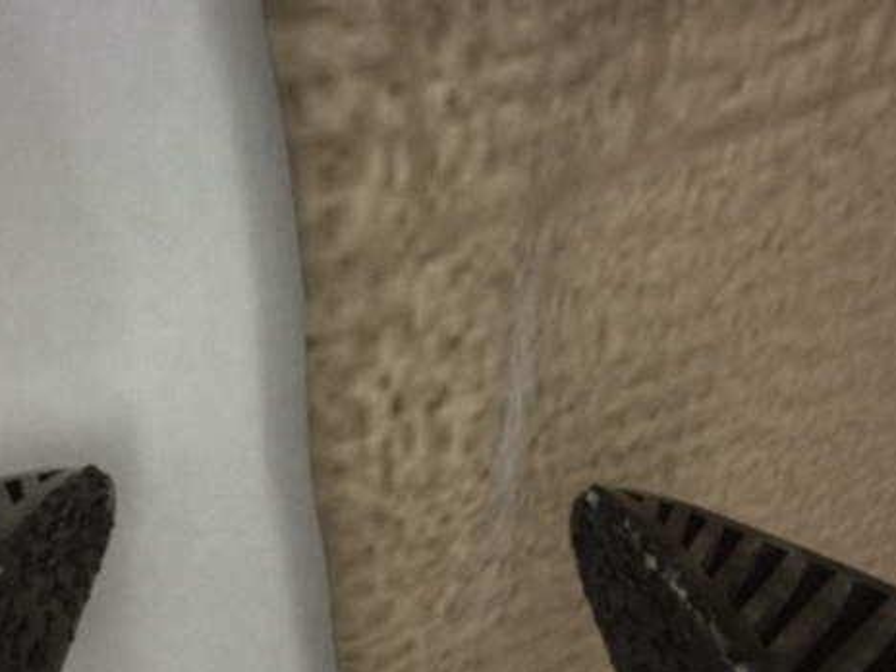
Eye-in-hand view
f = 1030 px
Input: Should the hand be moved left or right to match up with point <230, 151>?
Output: Left
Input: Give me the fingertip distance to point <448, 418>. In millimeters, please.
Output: Roughly 25 mm
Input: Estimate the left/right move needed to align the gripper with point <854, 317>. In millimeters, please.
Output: 73 mm to the right
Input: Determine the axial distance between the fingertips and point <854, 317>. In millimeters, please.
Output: Roughly 50 mm
